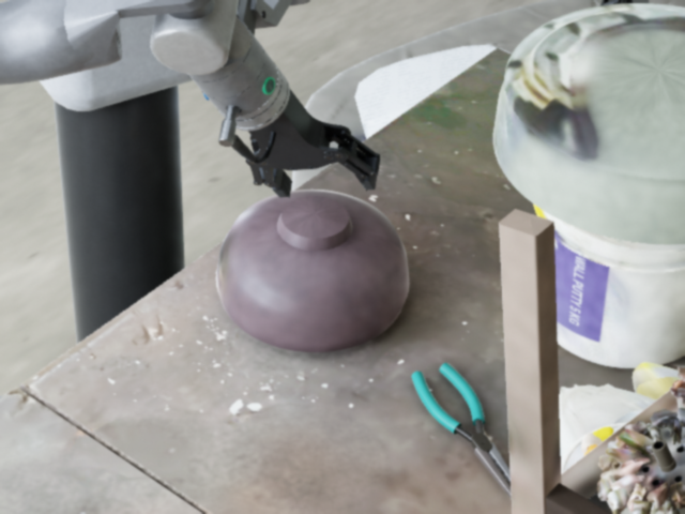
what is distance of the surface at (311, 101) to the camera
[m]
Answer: 3.09 meters
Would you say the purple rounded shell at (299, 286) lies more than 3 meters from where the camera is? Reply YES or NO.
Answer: NO
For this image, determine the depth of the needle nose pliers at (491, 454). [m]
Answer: 1.43 meters
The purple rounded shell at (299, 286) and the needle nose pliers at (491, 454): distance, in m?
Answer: 0.24 meters
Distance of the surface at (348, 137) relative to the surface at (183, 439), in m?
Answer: 0.32 meters
